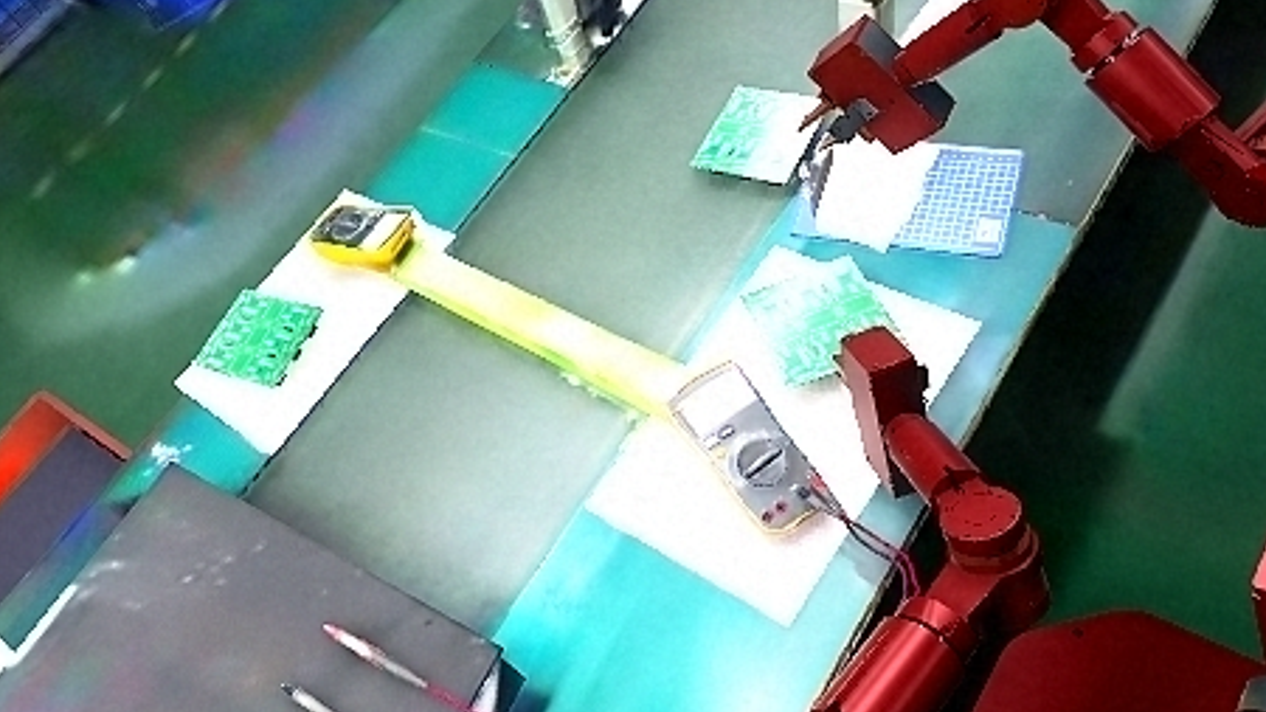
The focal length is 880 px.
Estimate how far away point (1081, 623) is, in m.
1.288
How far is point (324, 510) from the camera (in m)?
1.070
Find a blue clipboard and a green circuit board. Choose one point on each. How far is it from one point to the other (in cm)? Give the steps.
Blue clipboard: pixel (952, 223), depth ~ 101.9 cm
Green circuit board: pixel (786, 308), depth ~ 98.5 cm
Gap across the image ~ 22.4 cm
Depth gap = 101.9 - 98.5 = 3.4 cm
Straight-line distance = sqrt(gap across the image**2 + depth gap**2) = sqrt(22.4**2 + 3.4**2) = 22.7 cm
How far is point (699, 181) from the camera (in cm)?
117.2
